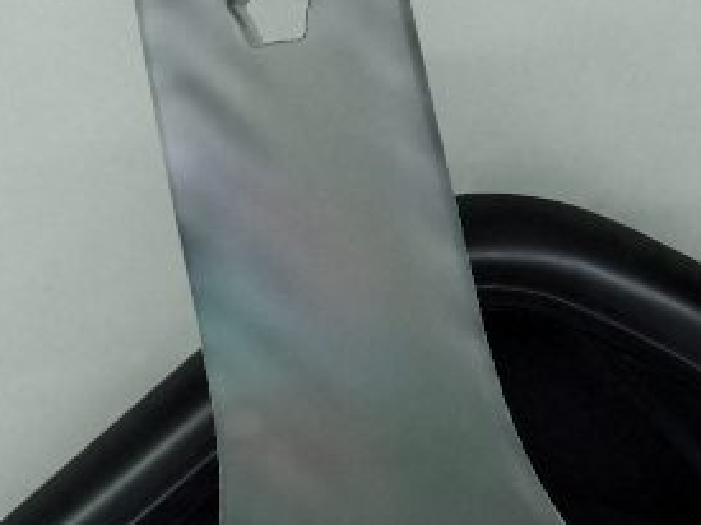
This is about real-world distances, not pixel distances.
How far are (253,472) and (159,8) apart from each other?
41 mm

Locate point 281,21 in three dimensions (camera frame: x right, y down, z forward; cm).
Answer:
(-0.9, -3.3, 19.2)

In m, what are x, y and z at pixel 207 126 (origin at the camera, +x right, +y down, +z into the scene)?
(-0.012, -0.012, 0.121)

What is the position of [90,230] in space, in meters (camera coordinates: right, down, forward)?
(-0.036, -0.004, 0.199)

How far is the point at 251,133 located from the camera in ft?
0.40

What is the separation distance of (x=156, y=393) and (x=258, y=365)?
5.4 centimetres

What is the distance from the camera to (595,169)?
7.51 inches

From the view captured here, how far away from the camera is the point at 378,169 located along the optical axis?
121 millimetres

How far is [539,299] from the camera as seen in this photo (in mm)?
163

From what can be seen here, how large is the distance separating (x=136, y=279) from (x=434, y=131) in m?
0.09

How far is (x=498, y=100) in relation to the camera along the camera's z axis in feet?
0.62

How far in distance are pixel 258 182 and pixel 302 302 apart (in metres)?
0.01

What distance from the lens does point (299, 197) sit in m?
0.12

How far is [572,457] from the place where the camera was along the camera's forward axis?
195 millimetres

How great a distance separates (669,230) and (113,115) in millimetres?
78

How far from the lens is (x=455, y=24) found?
190 mm

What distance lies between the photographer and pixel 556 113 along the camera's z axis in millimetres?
190
